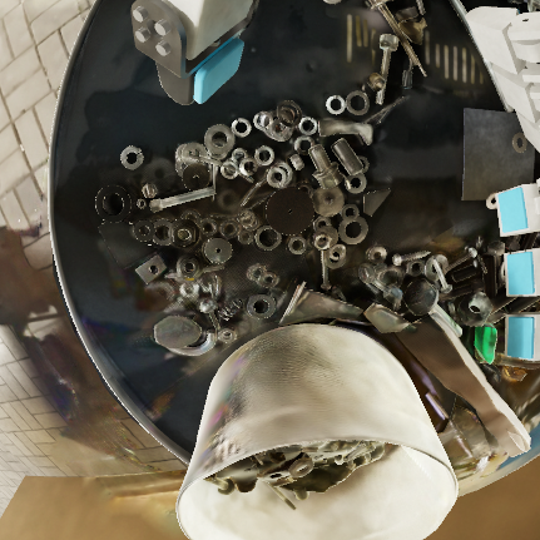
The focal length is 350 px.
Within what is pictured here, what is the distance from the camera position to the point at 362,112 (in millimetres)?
167

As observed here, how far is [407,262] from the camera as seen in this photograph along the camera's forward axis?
20.3cm

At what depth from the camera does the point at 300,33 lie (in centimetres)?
15.2

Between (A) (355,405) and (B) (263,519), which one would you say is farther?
(B) (263,519)

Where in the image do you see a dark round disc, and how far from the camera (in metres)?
(300, 198), 0.183 metres

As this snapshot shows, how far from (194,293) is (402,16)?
202 mm

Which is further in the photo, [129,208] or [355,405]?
[129,208]

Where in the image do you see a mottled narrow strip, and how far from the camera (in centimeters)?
[474, 435], 23.7 centimeters

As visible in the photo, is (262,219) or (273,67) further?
(262,219)

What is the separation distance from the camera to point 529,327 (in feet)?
0.472

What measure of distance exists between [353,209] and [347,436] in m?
0.121

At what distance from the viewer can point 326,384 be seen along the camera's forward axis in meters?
0.150

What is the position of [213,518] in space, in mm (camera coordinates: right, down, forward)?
(-34, 155, 178)

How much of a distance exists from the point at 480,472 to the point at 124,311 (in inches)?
14.47

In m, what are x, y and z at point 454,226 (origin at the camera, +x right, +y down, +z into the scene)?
(0.115, -0.025, 0.197)

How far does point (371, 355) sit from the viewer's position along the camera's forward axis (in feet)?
0.596

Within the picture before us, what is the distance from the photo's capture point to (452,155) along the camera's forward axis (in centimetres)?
17.9

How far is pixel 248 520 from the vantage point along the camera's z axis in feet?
0.654

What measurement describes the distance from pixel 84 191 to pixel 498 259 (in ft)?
0.844

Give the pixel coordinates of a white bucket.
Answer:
(372,525)
